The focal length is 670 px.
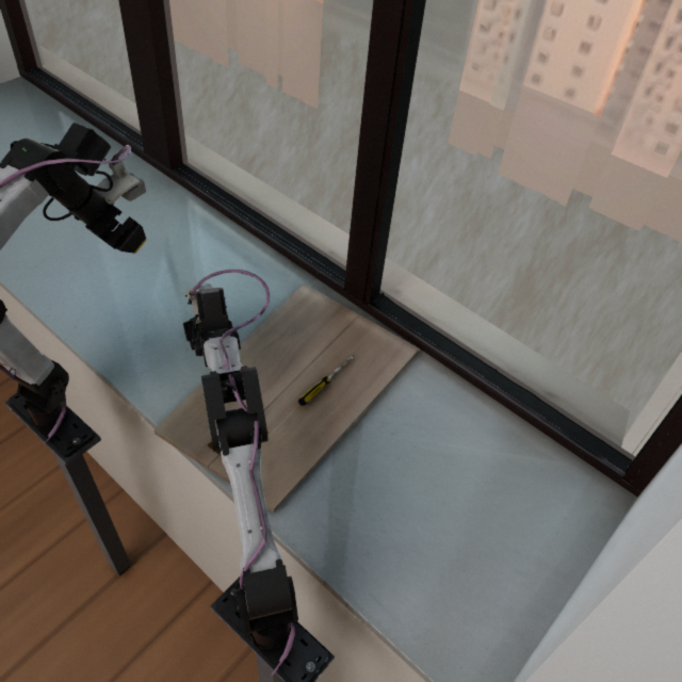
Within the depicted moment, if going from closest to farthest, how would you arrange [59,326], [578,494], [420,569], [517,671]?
[517,671] → [420,569] → [578,494] → [59,326]

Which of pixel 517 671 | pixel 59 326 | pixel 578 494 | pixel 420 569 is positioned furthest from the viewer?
pixel 59 326

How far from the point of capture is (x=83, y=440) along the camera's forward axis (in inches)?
51.64

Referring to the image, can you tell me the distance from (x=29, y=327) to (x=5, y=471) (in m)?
0.575

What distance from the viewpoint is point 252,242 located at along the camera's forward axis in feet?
5.795

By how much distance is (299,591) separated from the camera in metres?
1.389

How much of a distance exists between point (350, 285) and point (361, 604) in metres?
0.744

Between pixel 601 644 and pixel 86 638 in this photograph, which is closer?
pixel 601 644

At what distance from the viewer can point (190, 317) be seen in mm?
1578

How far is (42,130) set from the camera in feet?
6.733

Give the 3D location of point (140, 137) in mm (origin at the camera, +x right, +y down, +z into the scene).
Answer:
(-600, -606, 1993)

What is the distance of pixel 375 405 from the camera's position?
1.439 meters

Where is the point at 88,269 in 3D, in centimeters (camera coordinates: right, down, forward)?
(-62.8, -17.9, 166.4)

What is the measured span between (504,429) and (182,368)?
0.711 meters

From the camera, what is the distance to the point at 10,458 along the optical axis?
211.6 centimetres

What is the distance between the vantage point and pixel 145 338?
152.6 centimetres

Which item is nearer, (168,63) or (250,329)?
(250,329)

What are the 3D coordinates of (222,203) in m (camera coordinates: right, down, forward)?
(-0.323, -0.375, 1.815)

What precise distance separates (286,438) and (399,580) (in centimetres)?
35.3

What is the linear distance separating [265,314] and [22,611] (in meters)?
1.070

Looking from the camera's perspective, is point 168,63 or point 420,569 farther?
point 168,63

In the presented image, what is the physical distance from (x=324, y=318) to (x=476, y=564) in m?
0.652

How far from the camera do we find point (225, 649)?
178.2 cm
